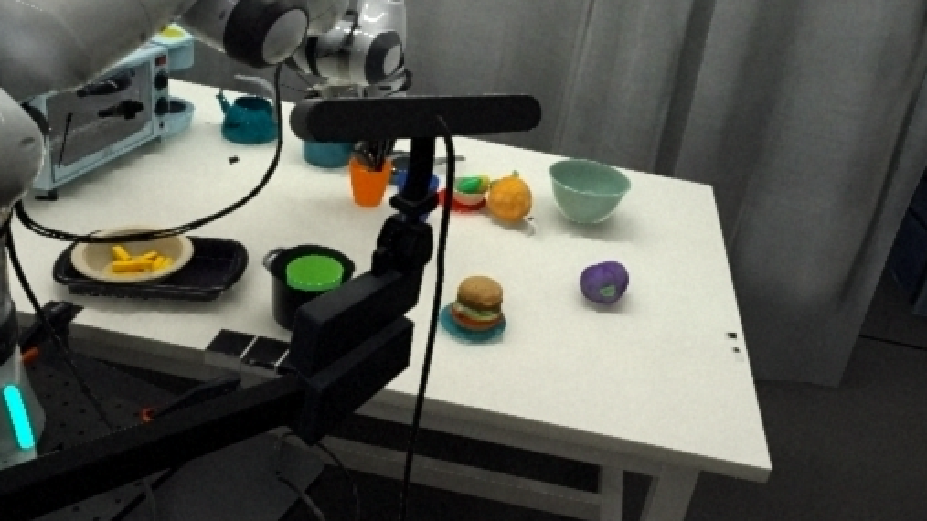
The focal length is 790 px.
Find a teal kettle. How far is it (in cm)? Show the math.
Pixel: (253, 117)
Opposite edges: (246, 76), (246, 144)
Span in the image = 144 - 76 = 68 px
Real span ≈ 14.1 cm
Distance = focal length · real span / span in the image = 790 · 14.1 / 68 = 163.8 cm
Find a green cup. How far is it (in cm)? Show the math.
Pixel: (298, 269)
Opposite edges: (287, 273), (341, 273)
Span in the image = 341 - 287 = 54 px
Real span ≈ 7.6 cm
Distance = focal length · real span / span in the image = 790 · 7.6 / 54 = 111.2 cm
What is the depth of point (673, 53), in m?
2.005
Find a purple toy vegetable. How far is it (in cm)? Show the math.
Pixel: (600, 280)
Opposite edges: (579, 282), (628, 282)
Span in the image = 628 - 579 = 49 px
Real span ≈ 8.3 cm
Distance = focal length · real span / span in the image = 790 · 8.3 / 49 = 133.8 cm
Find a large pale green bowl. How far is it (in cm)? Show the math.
Pixel: (593, 181)
Opposite edges: (552, 191), (628, 191)
Span in the image = 628 - 552 = 76 px
Real span ≈ 15.9 cm
Distance = focal length · real span / span in the image = 790 · 15.9 / 76 = 165.3 cm
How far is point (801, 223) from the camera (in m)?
2.258
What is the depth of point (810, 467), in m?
2.196
